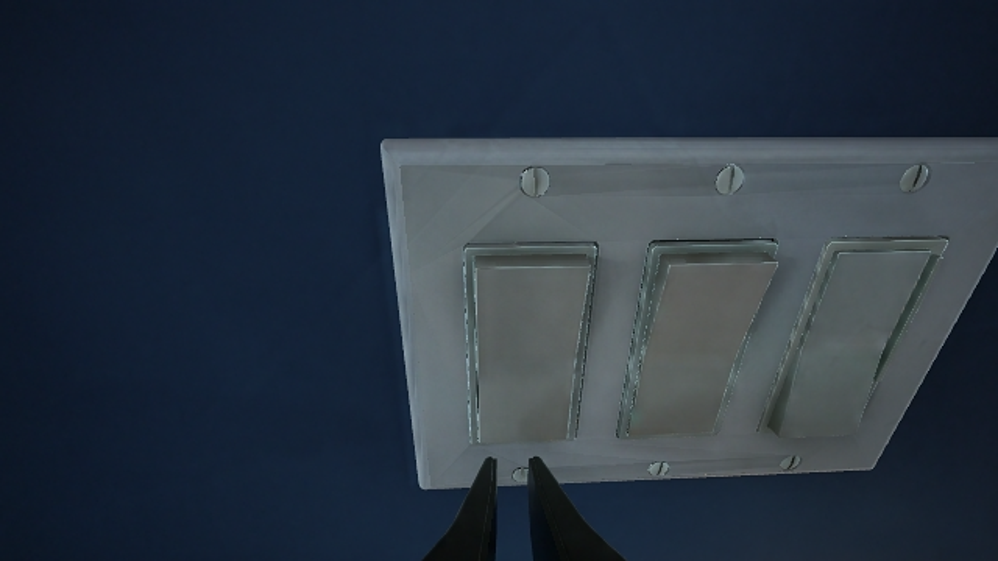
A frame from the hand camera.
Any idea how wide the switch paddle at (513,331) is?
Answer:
2.7 cm
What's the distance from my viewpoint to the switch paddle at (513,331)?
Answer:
11.0 cm
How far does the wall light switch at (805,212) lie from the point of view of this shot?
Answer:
10.4 cm
